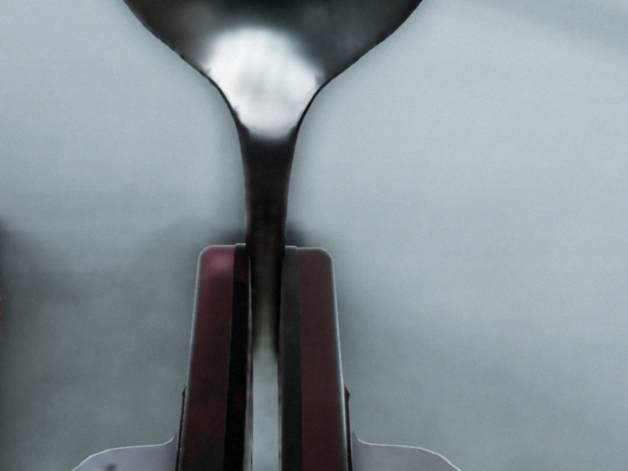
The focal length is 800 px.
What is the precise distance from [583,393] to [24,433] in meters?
0.096

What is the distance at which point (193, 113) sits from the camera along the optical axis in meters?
0.095

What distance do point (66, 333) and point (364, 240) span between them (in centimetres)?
4.8

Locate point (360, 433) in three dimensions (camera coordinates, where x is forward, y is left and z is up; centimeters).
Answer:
(14.2, -0.8, -3.5)

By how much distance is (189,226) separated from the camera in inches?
4.22

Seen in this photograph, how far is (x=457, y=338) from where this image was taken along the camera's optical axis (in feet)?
0.411

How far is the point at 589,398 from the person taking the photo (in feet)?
0.451

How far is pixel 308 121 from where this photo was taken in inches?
3.80

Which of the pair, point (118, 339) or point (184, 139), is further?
point (118, 339)

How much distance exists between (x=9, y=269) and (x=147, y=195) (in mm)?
25

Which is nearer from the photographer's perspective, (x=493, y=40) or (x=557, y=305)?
(x=493, y=40)

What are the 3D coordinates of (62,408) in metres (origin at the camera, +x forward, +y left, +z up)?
(0.135, 0.043, -0.030)

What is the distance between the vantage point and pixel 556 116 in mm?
98

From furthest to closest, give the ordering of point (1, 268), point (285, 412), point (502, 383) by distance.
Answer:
point (502, 383) > point (1, 268) > point (285, 412)

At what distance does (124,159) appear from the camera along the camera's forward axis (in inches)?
3.90

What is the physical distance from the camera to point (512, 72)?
0.093 metres

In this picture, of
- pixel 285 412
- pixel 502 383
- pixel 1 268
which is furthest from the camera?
pixel 502 383

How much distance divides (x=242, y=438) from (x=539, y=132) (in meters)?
0.052

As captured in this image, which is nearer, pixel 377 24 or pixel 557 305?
pixel 377 24

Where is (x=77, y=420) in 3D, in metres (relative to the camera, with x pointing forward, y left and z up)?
(0.137, 0.041, -0.032)

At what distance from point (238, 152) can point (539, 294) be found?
0.166 ft

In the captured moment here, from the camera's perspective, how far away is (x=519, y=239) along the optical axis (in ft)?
0.365

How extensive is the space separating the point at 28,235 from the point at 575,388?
3.56 inches
